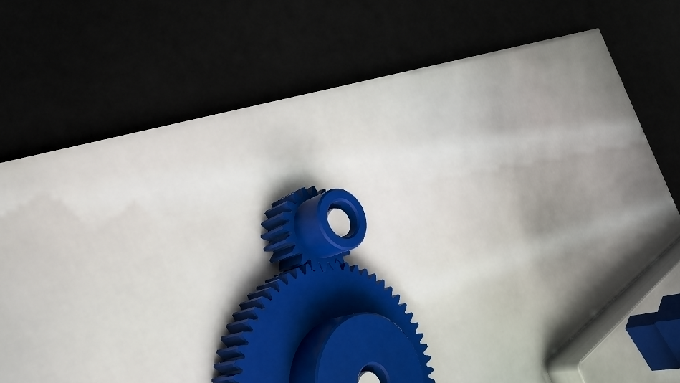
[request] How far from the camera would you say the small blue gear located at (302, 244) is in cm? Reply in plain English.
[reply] It's roughly 15.9 cm from the lens.
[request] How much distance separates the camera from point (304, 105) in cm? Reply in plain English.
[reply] It's roughly 18.8 cm from the lens.
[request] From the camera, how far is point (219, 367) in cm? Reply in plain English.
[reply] Roughly 14.6 cm.
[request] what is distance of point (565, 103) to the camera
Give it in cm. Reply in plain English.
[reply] Depth: 28.5 cm.
